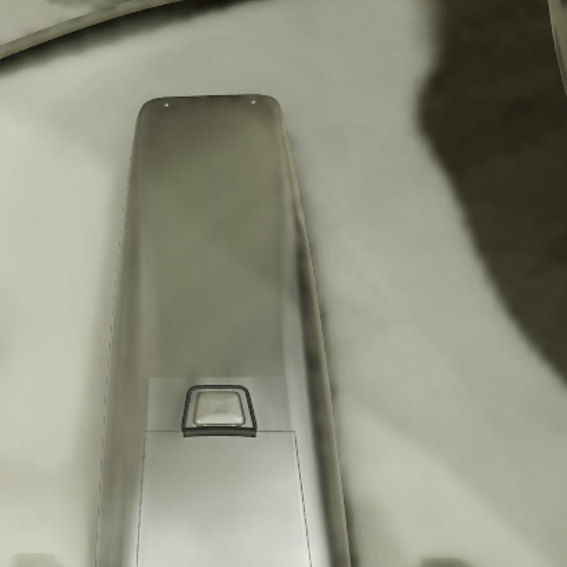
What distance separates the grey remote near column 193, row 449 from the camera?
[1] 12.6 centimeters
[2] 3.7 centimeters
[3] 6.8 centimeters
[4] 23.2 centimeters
3
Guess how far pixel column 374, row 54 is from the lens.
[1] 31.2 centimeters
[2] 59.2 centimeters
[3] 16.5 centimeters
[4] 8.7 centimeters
3
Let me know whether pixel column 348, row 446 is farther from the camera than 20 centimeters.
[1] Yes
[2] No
2
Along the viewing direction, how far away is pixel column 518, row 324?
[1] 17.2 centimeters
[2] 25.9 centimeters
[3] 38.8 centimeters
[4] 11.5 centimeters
4
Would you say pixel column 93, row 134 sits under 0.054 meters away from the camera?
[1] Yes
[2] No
2
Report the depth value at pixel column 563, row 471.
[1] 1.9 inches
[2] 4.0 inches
2
